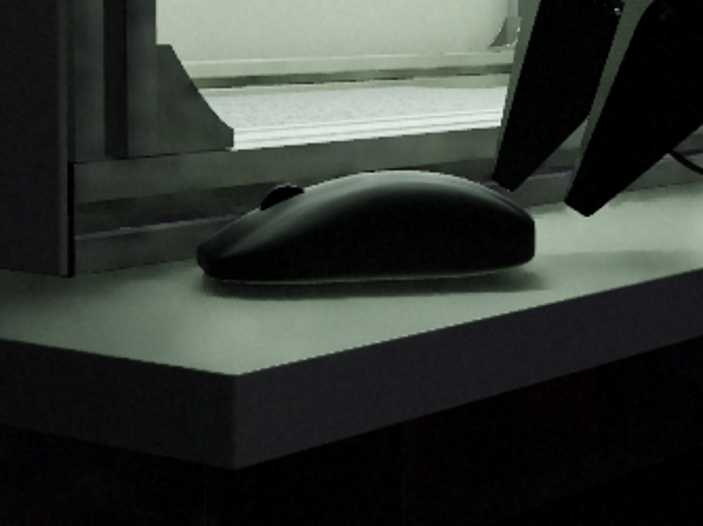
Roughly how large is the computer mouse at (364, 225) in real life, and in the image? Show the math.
Physical size ≈ 10.8 cm
Endpoints: (217, 232), (532, 219)
Size in the image = sqrt((532 - 217)^2 + (232 - 219)^2) = 315 px
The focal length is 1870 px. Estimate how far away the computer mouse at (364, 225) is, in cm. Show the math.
Depth = focal length * physical size / size in the image = 1870 * 10.8 / 315 = 64.1 cm
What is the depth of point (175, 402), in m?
0.493
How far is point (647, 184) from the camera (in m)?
0.963
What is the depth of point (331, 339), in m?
0.532
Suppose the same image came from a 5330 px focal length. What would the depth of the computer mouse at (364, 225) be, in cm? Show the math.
Depth = focal length * physical size / size in the image = 5330 * 10.8 / 315 = 182.7 cm
